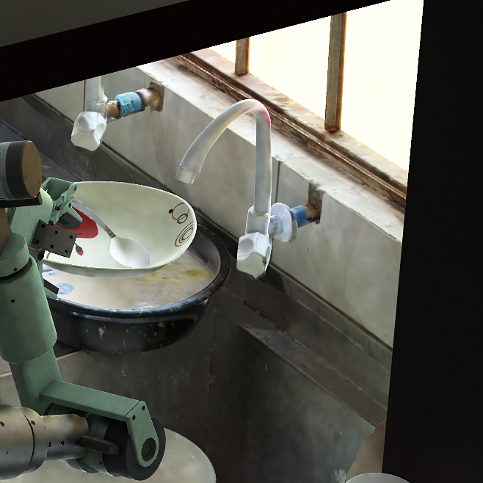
Operator: Looking at the picture, what's the actual width of the white tap knob at (91, 139)? Use meters.
Robot: 0.04 meters
Operator: The white tap knob at (91, 139) to the white tap at (294, 216), how far? Use meters.
Robot: 0.33 meters
